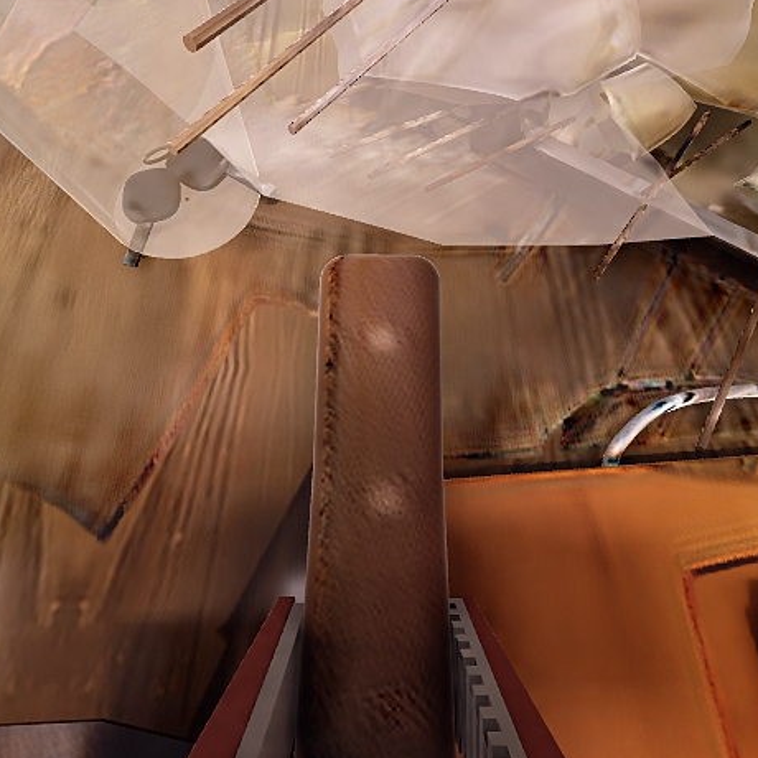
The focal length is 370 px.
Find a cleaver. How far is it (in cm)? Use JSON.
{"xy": [353, 625], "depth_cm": 7.2}
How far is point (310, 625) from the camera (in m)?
0.074
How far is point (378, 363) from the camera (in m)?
0.090
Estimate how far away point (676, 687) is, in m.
0.101
